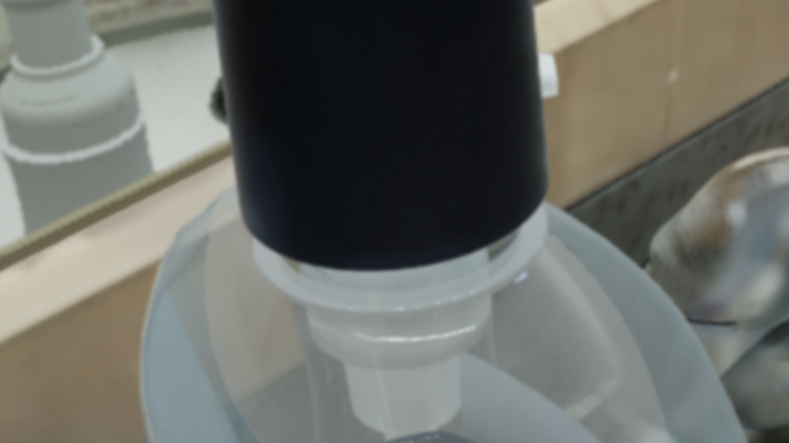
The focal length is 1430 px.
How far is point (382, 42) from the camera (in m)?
0.167
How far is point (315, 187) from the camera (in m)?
0.180
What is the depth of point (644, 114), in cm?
46.7
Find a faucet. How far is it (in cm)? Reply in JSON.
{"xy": [782, 199], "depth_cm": 40.1}
